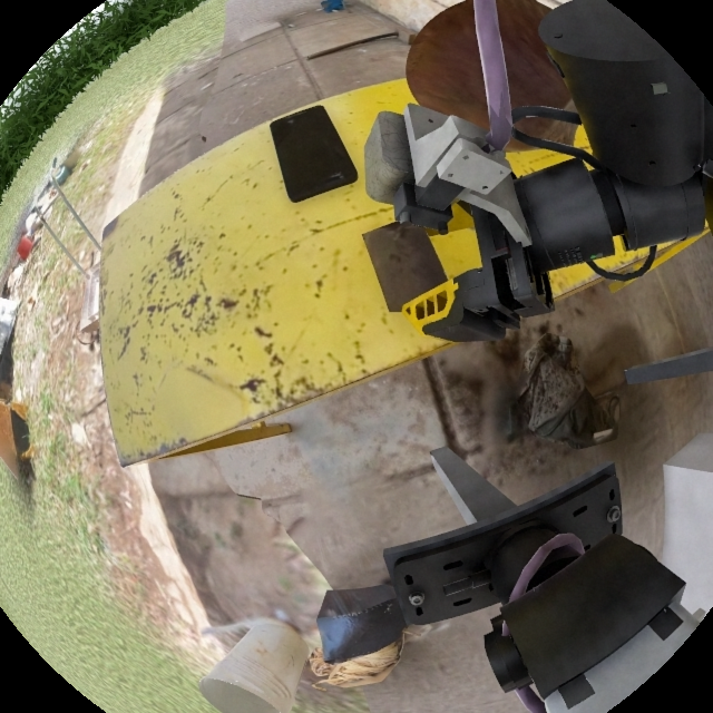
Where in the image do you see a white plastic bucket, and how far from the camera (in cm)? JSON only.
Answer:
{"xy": [260, 656], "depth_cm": 63.6}

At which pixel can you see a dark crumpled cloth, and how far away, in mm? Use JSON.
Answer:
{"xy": [559, 421], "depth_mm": 614}

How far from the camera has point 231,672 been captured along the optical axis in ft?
1.709

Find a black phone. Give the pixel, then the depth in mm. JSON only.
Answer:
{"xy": [298, 135], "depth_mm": 265}

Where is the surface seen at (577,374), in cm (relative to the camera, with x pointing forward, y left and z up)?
(62.1, -56.5, -4.7)

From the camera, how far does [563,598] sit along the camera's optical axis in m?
0.073

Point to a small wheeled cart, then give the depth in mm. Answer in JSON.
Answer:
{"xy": [93, 286], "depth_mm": 1215}

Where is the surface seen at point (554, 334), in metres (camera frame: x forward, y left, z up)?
(0.655, -0.509, 0.056)

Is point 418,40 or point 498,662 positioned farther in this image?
point 418,40

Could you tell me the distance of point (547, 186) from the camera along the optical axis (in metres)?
0.109

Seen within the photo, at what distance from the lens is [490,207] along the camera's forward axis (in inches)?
3.96

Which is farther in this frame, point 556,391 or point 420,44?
point 556,391

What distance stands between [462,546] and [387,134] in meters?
0.252

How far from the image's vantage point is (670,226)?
7.4 centimetres

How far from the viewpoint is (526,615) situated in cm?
7.7

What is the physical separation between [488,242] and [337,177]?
0.597 ft

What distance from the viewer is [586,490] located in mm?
171

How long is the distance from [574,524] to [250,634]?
1.297 meters

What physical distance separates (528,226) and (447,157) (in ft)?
0.246

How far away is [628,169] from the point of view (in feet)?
0.208

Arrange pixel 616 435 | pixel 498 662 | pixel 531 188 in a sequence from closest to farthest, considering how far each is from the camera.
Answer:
pixel 498 662 → pixel 531 188 → pixel 616 435
